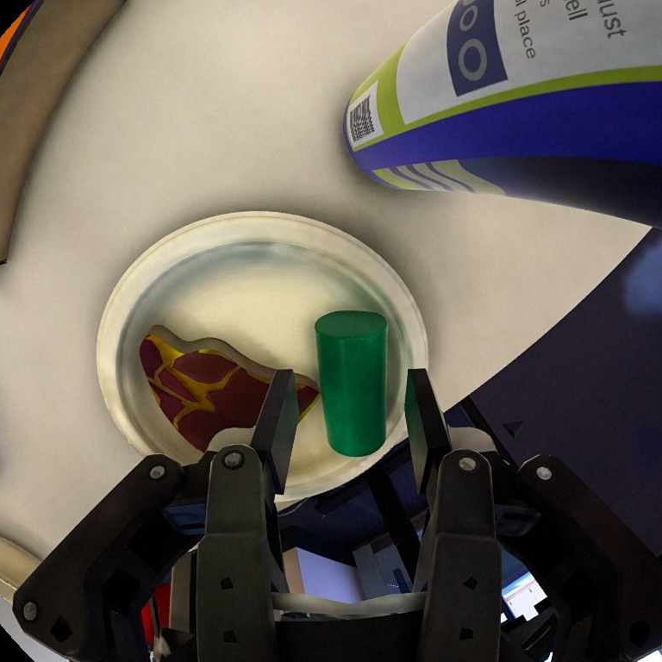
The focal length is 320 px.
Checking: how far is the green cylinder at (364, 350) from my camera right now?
11 cm
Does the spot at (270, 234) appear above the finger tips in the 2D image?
yes
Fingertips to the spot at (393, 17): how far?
16 cm
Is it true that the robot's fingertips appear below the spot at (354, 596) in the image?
no
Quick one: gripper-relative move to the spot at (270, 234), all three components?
3 cm left / 5 cm up / 2 cm forward
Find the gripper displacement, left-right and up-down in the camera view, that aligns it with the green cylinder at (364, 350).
0 cm right / 1 cm up
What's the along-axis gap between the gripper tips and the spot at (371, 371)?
1 cm
